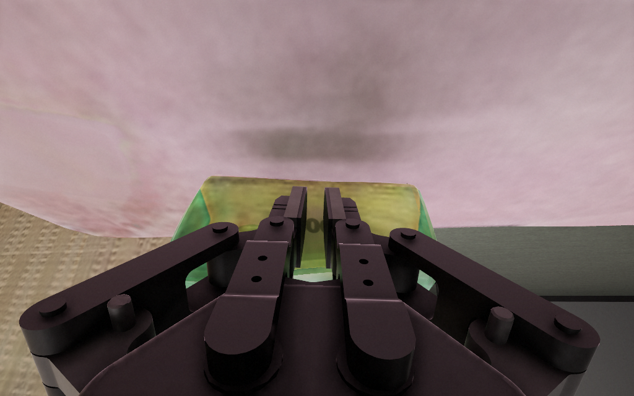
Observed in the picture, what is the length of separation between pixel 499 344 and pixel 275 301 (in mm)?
54

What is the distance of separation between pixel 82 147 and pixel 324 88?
0.618ft

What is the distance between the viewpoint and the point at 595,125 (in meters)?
0.202

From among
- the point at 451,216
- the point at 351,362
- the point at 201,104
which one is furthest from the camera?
the point at 451,216

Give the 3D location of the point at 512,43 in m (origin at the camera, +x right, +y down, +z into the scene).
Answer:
(0.090, -0.071, 0.153)

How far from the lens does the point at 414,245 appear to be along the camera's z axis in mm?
105

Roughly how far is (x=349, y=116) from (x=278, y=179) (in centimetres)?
6.0

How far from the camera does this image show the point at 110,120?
214 millimetres

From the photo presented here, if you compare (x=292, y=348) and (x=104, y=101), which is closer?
(x=292, y=348)

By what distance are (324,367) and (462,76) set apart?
0.161 metres

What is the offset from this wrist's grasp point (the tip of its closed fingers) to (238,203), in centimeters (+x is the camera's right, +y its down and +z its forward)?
(-3.9, -0.4, 1.3)

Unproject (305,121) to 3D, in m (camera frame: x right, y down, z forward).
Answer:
(-0.007, -0.048, 0.208)

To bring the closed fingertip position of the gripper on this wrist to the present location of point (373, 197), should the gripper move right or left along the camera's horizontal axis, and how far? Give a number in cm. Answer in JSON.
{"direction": "right", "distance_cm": 3.0}

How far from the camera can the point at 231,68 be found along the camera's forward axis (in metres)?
0.172

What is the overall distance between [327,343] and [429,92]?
155 mm

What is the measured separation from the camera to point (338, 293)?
8.4cm

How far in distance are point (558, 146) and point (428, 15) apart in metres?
0.148

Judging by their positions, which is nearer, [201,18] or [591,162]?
[201,18]

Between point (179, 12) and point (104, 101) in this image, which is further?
point (104, 101)

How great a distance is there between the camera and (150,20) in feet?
0.485

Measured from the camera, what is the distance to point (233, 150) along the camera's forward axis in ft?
0.791

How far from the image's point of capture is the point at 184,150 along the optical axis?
0.798 feet

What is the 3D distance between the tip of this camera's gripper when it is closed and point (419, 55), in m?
0.091

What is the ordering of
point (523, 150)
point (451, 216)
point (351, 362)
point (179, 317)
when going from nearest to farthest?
point (351, 362), point (179, 317), point (523, 150), point (451, 216)

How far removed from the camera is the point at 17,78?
0.183 meters

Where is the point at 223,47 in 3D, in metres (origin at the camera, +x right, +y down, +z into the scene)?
(-0.045, -0.072, 0.160)

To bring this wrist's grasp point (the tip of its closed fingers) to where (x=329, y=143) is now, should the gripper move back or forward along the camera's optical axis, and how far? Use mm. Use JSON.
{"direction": "forward", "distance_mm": 74}
